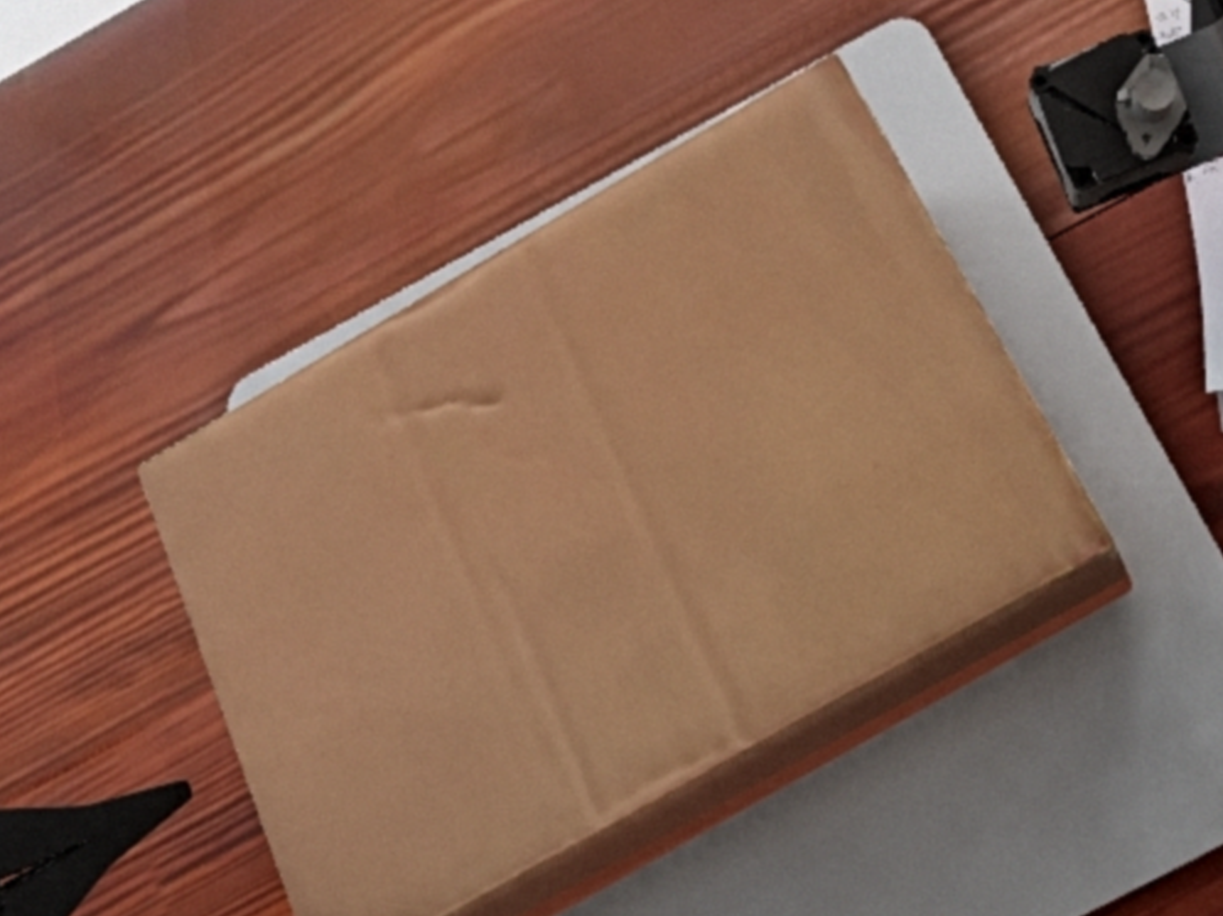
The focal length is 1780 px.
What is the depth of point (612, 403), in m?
0.433
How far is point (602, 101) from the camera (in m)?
0.611
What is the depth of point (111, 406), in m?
0.621
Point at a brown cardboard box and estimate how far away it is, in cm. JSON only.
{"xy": [762, 303], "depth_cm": 43.1}
